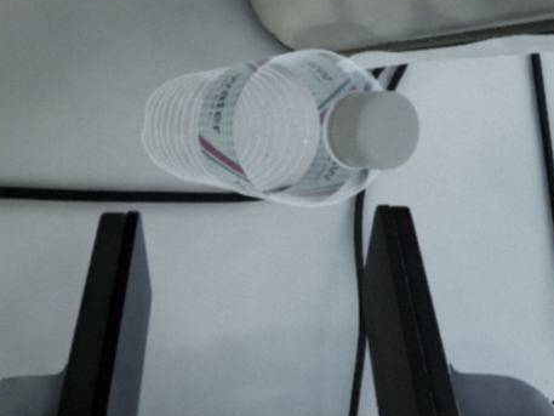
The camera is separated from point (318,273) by 45.7 cm.
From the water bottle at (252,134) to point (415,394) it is 18.4 cm.
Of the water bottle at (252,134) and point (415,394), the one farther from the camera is the water bottle at (252,134).
